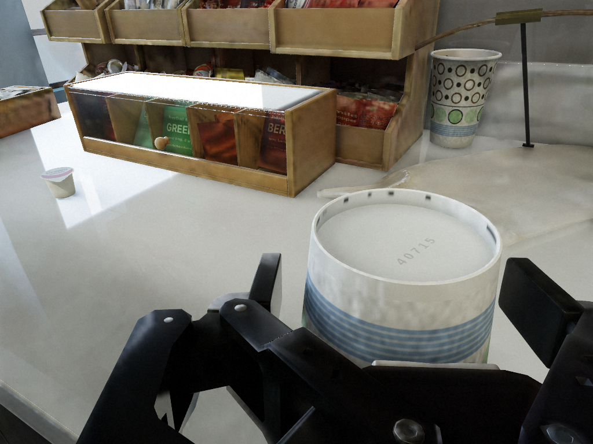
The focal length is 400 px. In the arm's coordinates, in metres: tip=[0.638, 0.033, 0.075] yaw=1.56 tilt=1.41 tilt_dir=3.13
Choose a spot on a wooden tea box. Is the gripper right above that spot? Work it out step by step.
Wooden tea box: pixel (227, 141)
Spot straight below the gripper: (369, 409)
Gap right in the image ~ -0.126 m
Gap up in the image ~ 0.293 m
Image right, in the arm's axes = (cos(yaw), sin(yaw)) = (cos(1.56), sin(1.56)) = (0.011, 1.000)
Image up, in the arm's axes = (-sin(yaw), cos(yaw)) = (-1.000, 0.011)
Move = gap right * image right + gap up * image up = -0.126 * (0.011, 1.000) + 0.293 * (-1.000, 0.011) = (-0.294, -0.123) m
New position = tip + move = (0.638, 0.033) + (-0.294, -0.123) = (0.344, -0.090) m
Distance to move = sqrt((-0.294)**2 + (-0.123)**2) = 0.319 m
Lined up (within 0.02 m)? 0.319 >= 0.02, so no
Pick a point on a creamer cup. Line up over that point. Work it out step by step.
Creamer cup: pixel (62, 186)
Spot straight below the gripper: (369, 409)
Gap right in the image ~ -0.312 m
Gap up in the image ~ 0.259 m
Image right, in the arm's axes = (cos(yaw), sin(yaw)) = (cos(1.56), sin(1.56)) = (0.011, 1.000)
Image up, in the arm's axes = (-sin(yaw), cos(yaw)) = (-1.000, 0.011)
Move = gap right * image right + gap up * image up = -0.312 * (0.011, 1.000) + 0.259 * (-1.000, 0.011) = (-0.262, -0.309) m
New position = tip + move = (0.638, 0.033) + (-0.262, -0.309) = (0.376, -0.276) m
Distance to move = sqrt((-0.262)**2 + (-0.309)**2) = 0.405 m
Already lined up (within 0.02 m)? 0.405 >= 0.02, so no
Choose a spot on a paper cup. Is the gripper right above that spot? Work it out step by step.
Paper cup: pixel (456, 99)
Spot straight below the gripper: (369, 409)
Gap right in the image ~ 0.157 m
Gap up in the image ~ 0.403 m
Image right, in the arm's axes = (cos(yaw), sin(yaw)) = (cos(1.56), sin(1.56)) = (0.011, 1.000)
Image up, in the arm's axes = (-sin(yaw), cos(yaw)) = (-1.000, 0.011)
Move = gap right * image right + gap up * image up = 0.157 * (0.011, 1.000) + 0.403 * (-1.000, 0.011) = (-0.401, 0.161) m
New position = tip + move = (0.638, 0.033) + (-0.401, 0.161) = (0.237, 0.194) m
Distance to move = sqrt((-0.401)**2 + 0.161**2) = 0.432 m
Lined up (within 0.02 m)? 0.432 >= 0.02, so no
